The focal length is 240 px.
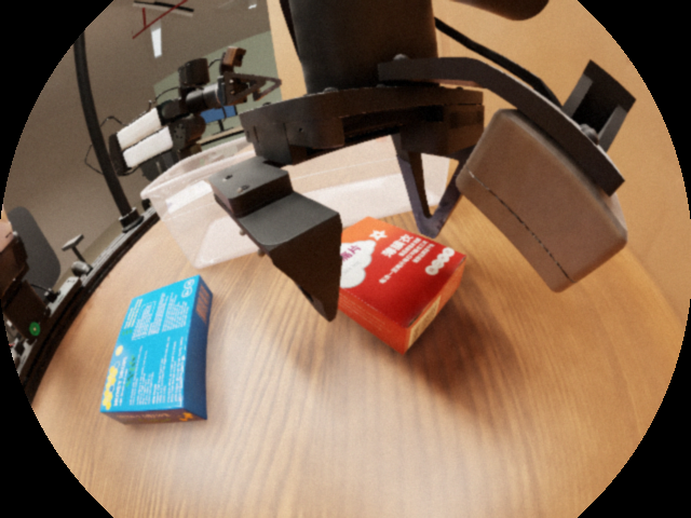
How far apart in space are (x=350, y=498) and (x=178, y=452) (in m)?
0.102

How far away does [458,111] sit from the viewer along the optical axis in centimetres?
7.4

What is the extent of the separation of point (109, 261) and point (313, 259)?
0.418 m

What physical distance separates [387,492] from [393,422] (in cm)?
3.8

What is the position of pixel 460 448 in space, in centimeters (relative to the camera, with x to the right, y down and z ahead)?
(5.5, 9.1, 8.1)

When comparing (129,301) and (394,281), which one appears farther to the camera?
(129,301)

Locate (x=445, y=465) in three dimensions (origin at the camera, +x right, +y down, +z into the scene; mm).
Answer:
(47, 97, 76)

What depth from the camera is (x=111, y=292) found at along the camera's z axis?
20.8cm

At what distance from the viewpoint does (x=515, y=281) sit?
0.155 meters

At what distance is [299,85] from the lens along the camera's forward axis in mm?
801

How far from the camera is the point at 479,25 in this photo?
0.337m

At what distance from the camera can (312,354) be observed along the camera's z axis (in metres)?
0.136

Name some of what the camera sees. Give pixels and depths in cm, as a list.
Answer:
- small blue box (145, 354): 11.1 cm

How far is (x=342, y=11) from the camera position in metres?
0.046

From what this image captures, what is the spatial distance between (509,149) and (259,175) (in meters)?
0.070

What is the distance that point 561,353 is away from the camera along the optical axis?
0.331 ft

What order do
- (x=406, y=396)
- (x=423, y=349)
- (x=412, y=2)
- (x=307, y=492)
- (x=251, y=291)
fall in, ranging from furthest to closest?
(x=251, y=291) > (x=423, y=349) > (x=406, y=396) > (x=307, y=492) > (x=412, y=2)

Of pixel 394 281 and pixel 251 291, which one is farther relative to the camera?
pixel 251 291
